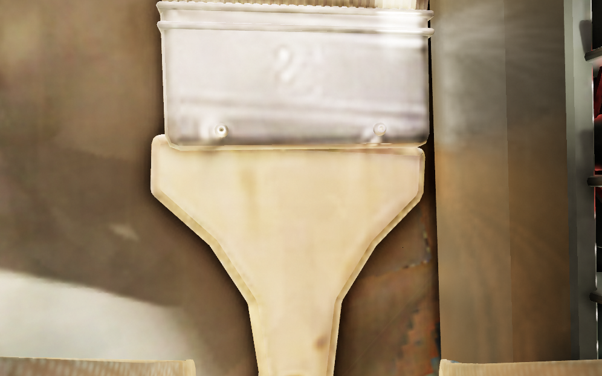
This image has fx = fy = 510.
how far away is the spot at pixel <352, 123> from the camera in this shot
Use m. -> Roughly 0.115 meters.
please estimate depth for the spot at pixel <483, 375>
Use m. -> The spot at pixel <483, 375> sits about 0.065 meters away.
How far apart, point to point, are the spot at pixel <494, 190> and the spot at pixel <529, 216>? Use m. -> Around 0.013 meters, point to point.
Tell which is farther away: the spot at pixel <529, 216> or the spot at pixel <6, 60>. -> The spot at pixel <6, 60> is the more distant one.
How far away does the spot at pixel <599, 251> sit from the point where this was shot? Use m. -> Maybe 0.087 meters.
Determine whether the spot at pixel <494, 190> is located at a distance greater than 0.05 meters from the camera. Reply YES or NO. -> YES
